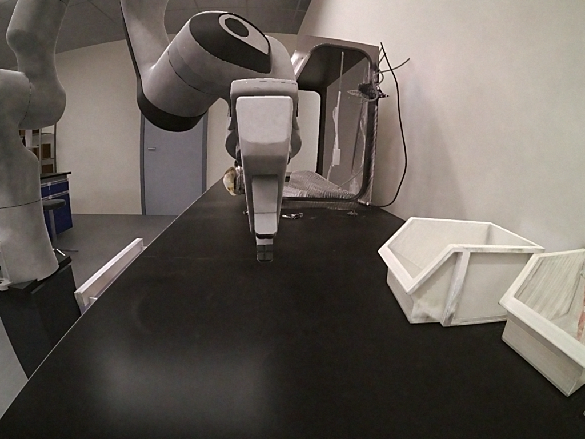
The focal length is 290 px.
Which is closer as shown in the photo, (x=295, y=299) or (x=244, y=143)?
(x=244, y=143)

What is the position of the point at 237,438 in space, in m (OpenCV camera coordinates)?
(-0.043, 0.172, 0.179)

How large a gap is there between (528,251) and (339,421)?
13.00 inches

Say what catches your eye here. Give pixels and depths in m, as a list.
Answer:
- white bin [444,280]: 0.332 m

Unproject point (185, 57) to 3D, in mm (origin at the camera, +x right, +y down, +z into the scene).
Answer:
(-112, -170, 256)

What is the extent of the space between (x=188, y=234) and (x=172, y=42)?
1.664ft

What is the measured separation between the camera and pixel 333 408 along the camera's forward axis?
21.6cm

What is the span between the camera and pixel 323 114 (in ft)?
5.319

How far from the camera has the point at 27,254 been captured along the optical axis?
1.194 feet

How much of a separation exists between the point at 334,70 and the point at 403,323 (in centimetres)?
118.7

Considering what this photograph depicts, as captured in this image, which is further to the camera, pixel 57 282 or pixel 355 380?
pixel 57 282

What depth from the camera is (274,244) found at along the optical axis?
0.660 m

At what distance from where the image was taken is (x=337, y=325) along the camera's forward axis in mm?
351

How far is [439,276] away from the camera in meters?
0.331

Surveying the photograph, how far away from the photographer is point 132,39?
307 mm

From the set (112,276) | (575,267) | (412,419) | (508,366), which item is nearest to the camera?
(412,419)

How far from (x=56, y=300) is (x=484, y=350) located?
0.716m

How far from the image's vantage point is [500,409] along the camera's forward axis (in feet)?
0.606
